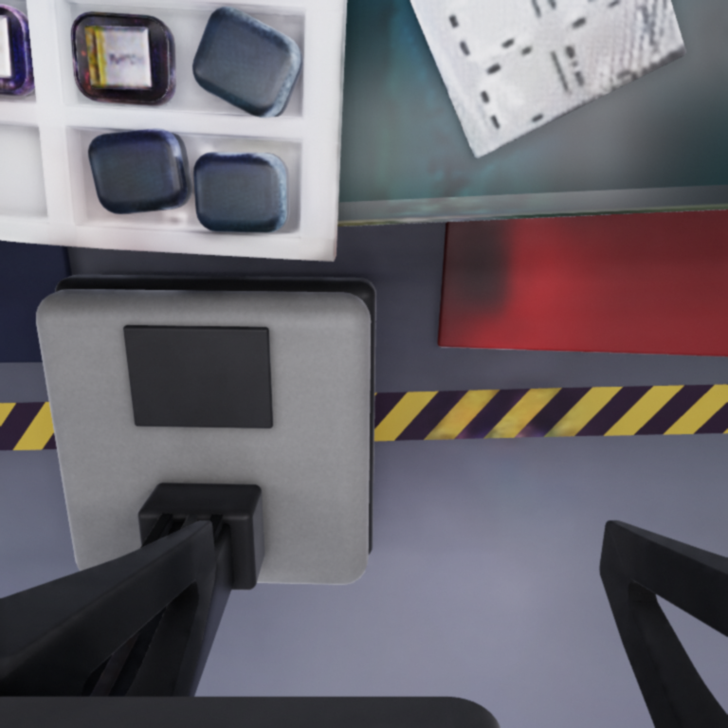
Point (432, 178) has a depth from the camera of 33 cm.
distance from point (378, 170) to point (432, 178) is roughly 3 cm
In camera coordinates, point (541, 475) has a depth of 112 cm.
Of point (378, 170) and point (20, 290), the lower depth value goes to point (378, 170).
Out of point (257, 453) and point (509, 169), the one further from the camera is point (257, 453).
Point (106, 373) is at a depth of 87 cm.
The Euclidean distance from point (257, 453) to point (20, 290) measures 49 cm.
